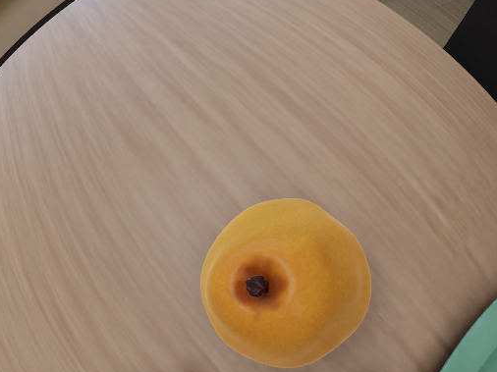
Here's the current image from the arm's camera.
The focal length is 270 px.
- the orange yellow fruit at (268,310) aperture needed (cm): 5.9
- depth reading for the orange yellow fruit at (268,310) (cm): 6.6
